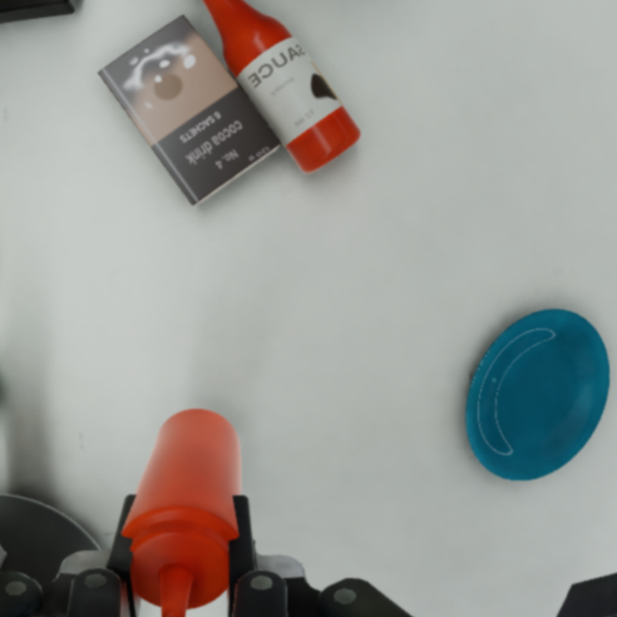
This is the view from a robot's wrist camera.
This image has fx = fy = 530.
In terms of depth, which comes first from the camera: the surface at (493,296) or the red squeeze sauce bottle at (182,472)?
the red squeeze sauce bottle at (182,472)
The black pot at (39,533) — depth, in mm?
212 millimetres
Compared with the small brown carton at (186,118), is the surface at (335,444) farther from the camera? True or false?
true
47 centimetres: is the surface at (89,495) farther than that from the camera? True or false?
false
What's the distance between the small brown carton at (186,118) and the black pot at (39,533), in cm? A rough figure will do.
20 centimetres
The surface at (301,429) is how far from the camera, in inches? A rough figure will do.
10 inches
